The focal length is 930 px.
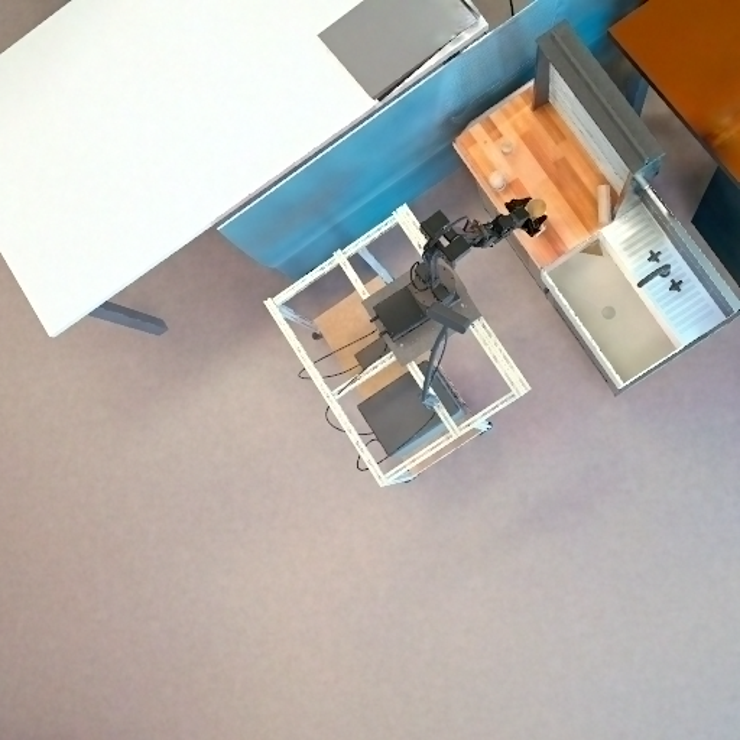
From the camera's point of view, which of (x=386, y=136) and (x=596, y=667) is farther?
(x=596, y=667)

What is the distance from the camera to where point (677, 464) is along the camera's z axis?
8.713 feet

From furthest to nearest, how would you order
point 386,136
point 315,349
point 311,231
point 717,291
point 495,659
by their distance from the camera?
point 315,349 > point 495,659 > point 311,231 > point 386,136 > point 717,291

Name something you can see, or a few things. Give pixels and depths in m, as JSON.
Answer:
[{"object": "flat grey rectangle", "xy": [377, 67], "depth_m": 2.167}]

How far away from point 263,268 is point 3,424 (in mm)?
1014

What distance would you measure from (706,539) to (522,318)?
2.687 feet

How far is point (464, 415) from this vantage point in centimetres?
256.0

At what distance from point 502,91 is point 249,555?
1553 mm

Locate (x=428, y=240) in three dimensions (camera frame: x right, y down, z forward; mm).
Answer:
(115, -254, 1821)

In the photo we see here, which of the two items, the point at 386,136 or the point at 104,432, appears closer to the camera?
the point at 386,136

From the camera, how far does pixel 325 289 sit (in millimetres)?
2891

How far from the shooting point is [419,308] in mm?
2148

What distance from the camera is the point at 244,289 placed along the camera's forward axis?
9.647ft

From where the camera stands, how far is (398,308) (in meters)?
2.16

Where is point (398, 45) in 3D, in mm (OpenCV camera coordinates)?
(66, -758, 2163)

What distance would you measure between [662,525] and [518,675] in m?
0.60

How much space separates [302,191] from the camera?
2253 millimetres

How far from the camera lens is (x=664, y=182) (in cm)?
272.7
